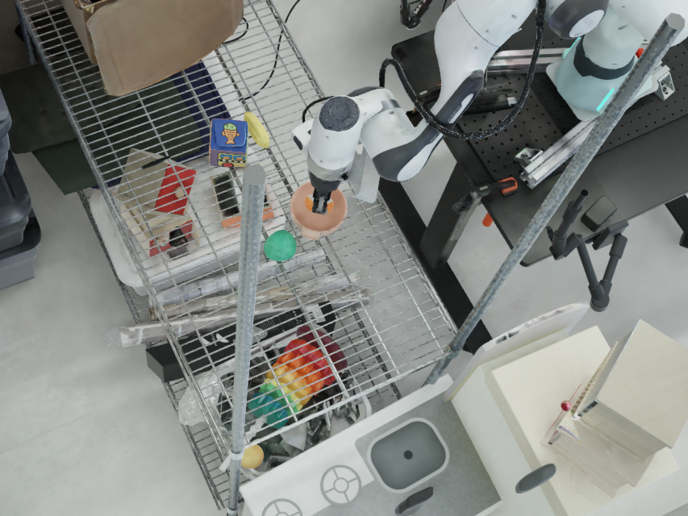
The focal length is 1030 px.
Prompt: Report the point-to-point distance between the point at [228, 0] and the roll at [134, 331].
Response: 0.87m

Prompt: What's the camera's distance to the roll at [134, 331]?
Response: 2.61m

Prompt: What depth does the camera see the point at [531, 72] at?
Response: 1.79m

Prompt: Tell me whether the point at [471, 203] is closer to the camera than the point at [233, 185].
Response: Yep

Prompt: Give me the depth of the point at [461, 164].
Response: 2.27m

